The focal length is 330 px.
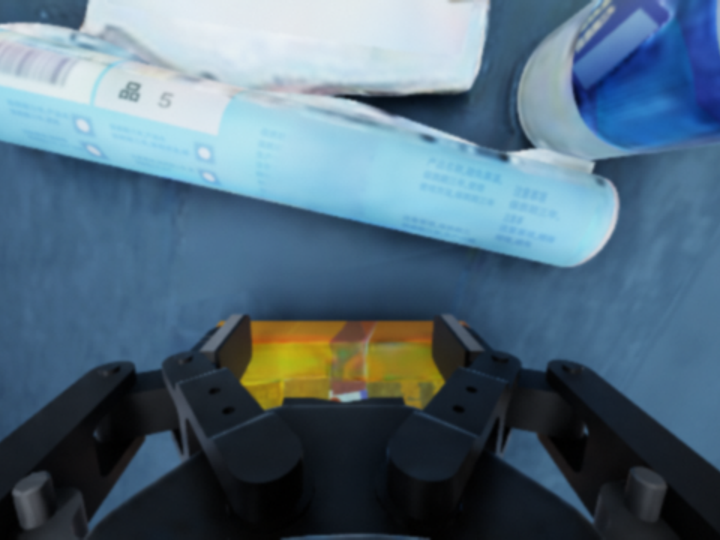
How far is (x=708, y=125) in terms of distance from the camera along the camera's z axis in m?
0.103

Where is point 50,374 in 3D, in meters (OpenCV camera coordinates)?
(-0.195, 0.066, 0.198)

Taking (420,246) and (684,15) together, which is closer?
(684,15)

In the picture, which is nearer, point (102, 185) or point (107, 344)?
point (102, 185)

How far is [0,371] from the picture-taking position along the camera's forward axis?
196 mm

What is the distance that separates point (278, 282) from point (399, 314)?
0.249 feet

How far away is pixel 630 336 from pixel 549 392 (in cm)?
16.7

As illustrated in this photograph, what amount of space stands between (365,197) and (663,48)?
101 mm

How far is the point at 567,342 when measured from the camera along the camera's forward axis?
0.703 feet

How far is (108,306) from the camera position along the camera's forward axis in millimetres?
191

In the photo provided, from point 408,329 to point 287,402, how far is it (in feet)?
0.385

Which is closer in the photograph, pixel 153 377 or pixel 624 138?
pixel 153 377

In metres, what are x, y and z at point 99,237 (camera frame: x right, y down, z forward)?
(-0.149, -0.018, 0.182)

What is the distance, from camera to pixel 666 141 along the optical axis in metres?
0.122

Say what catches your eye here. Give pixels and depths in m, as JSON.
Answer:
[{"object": "light blue tube", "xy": [72, 110], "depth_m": 0.126}]

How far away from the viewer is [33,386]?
20.0 centimetres

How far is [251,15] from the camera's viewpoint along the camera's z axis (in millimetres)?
133

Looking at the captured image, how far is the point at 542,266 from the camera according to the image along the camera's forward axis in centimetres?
20.2
